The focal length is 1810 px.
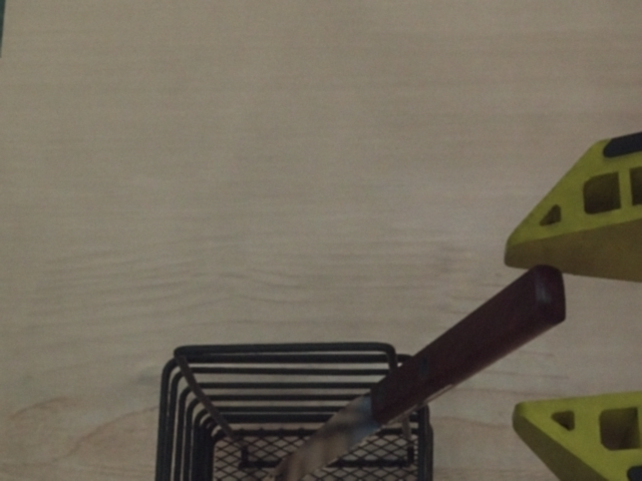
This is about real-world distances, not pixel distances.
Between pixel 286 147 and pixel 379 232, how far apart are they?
5.1 centimetres

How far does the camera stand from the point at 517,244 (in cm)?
48.2

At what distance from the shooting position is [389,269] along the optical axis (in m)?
0.691

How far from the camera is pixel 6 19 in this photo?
2.429 ft

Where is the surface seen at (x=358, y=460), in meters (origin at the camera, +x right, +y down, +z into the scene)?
(0.013, 0.079, 0.649)

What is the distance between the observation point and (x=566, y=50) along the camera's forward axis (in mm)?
714

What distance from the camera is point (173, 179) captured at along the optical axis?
711mm

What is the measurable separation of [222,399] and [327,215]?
5.00 inches

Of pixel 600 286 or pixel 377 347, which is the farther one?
pixel 600 286

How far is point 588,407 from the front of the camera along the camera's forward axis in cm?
45.6

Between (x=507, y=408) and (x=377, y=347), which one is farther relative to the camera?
(x=507, y=408)

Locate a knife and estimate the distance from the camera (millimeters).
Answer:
(442, 358), 504 millimeters

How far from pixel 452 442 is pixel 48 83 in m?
0.219

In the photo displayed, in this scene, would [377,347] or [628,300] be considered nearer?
[377,347]

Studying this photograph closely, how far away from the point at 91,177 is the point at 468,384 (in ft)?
0.558

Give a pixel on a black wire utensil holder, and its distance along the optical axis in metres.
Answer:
(166, 438), 0.544 metres

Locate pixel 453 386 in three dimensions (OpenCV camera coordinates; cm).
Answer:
(3.7, 4.1, 50.9)

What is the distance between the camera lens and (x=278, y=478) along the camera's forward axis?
612 mm

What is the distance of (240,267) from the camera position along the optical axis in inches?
27.42
